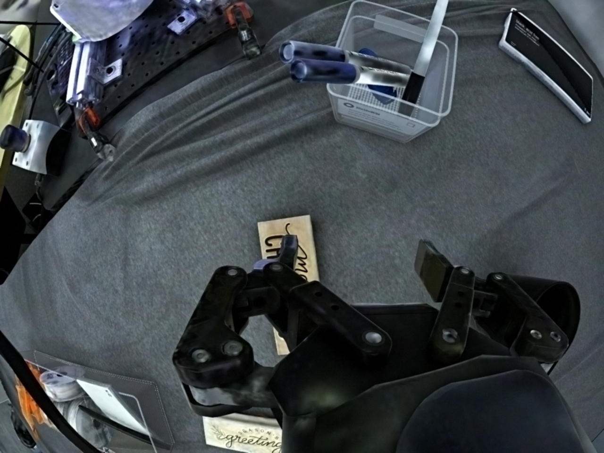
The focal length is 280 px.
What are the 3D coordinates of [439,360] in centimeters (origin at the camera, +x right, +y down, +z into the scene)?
(4.1, 4.0, 7.1)

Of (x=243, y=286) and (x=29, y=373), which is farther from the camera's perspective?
(x=243, y=286)

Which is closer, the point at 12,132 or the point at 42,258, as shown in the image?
the point at 12,132

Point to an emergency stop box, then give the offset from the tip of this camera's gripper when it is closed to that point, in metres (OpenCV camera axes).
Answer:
(35,147), offset (-0.414, -0.125, 0.086)

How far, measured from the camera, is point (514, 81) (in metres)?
0.28

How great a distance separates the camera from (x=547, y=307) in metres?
0.21

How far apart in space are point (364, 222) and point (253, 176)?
129 millimetres

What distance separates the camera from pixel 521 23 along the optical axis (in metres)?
0.26

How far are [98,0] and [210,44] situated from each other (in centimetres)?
16.8

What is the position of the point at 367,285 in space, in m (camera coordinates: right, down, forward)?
(0.069, 0.061, 0.284)

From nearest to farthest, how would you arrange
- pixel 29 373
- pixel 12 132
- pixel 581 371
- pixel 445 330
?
1. pixel 29 373
2. pixel 445 330
3. pixel 12 132
4. pixel 581 371

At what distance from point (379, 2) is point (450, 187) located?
26.9cm

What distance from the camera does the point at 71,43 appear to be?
0.30 meters

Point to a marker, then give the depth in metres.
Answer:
(305,69), 0.151 metres

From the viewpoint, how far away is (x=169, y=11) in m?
0.30

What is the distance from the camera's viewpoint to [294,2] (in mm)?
303

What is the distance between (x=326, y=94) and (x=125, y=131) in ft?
0.81

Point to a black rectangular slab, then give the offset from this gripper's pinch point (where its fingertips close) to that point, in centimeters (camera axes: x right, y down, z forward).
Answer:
(567, 80), offset (37.1, -23.5, 7.4)

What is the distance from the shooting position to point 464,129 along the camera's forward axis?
0.920 feet

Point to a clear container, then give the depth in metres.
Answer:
(405, 128), 0.231 metres

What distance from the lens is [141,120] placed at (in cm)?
27.8
